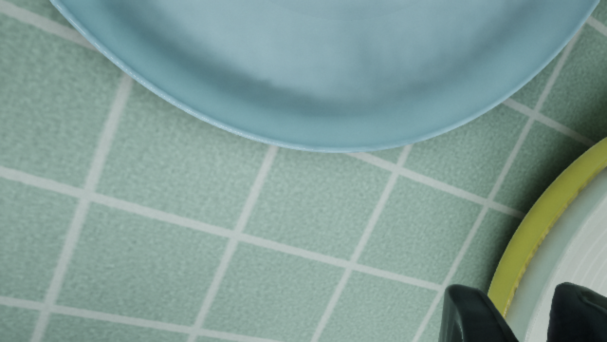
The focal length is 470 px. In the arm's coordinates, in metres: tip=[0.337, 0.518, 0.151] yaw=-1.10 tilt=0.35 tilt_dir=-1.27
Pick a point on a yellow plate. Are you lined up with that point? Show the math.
Yellow plate: pixel (561, 200)
Spot straight below the gripper: (384, 211)
Error right in the picture: about 0.063 m
Error up in the picture: about 0.003 m
Picture right, in the arm's axes = (cos(yaw), sin(yaw)) = (cos(-1.10), sin(-1.10)) = (0.454, -0.891)
Picture up, in the arm's axes = (-sin(yaw), cos(yaw)) = (0.891, 0.454)
Move = error right * picture right + error up * picture up = 0.063 * (0.454, -0.891) + 0.003 * (0.891, 0.454) = (0.031, -0.055) m
New position = tip + move = (0.337, 0.518) + (0.031, -0.055) = (0.368, 0.463) m
Length of the move = sqrt(0.031^2 + (-0.055)^2) = 0.063 m
Lined up (within 0.02 m)? 0.063 >= 0.02, so no
